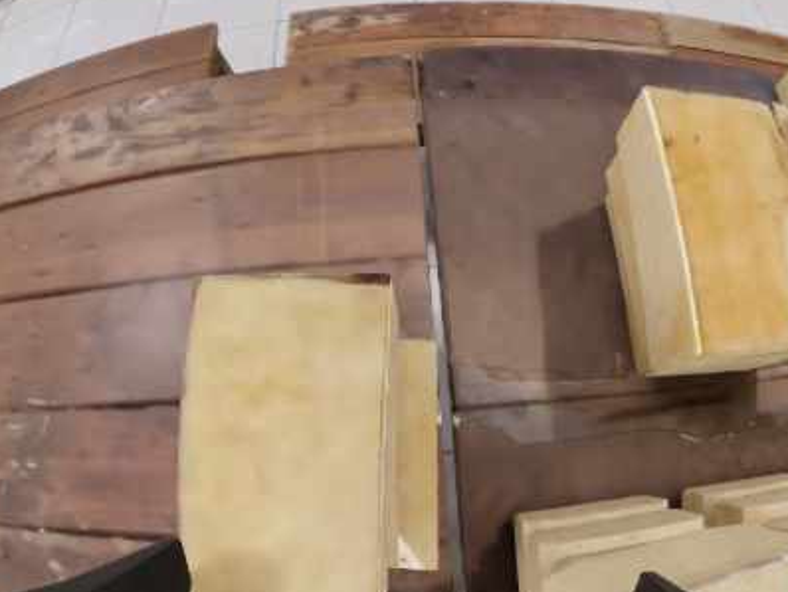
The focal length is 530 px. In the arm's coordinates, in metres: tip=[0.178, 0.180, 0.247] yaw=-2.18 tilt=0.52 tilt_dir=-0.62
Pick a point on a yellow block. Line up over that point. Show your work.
Yellow block: at (294, 381)
Spot straight below the gripper: (417, 501)
Gap right in the image ~ -0.050 m
Gap up in the image ~ 0.051 m
Image right, in the arm's axes = (cos(yaw), sin(yaw)) = (cos(-2.18), sin(-2.18)) = (-0.572, -0.820)
Image up, in the arm's axes = (-sin(yaw), cos(yaw)) = (0.820, -0.572)
Move = gap right * image right + gap up * image up = -0.050 * (-0.572, -0.820) + 0.051 * (0.820, -0.572) = (0.070, 0.012) m
New position = tip + move = (0.178, 0.180) + (0.070, 0.012) = (0.248, 0.192) m
Length of the move = sqrt(0.070**2 + 0.012**2) = 0.071 m
Lined up to begin with (within 0.02 m)? 0.071 >= 0.02, so no
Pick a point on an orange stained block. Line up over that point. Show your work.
Orange stained block: at (761, 260)
Spot straight below the gripper: (417, 501)
Gap right in the image ~ 0.151 m
Gap up in the image ~ 0.120 m
Image right, in the arm's axes = (cos(yaw), sin(yaw)) = (cos(-2.18), sin(-2.18)) = (-0.572, -0.820)
Image up, in the arm's axes = (-sin(yaw), cos(yaw)) = (0.820, -0.572)
Move = gap right * image right + gap up * image up = 0.151 * (-0.572, -0.820) + 0.120 * (0.820, -0.572) = (0.012, -0.192) m
New position = tip + move = (0.178, 0.180) + (0.012, -0.192) = (0.190, -0.012) m
Length of the move = sqrt(0.012**2 + (-0.192)**2) = 0.192 m
Lined up to begin with (within 0.02 m)? 0.192 >= 0.02, so no
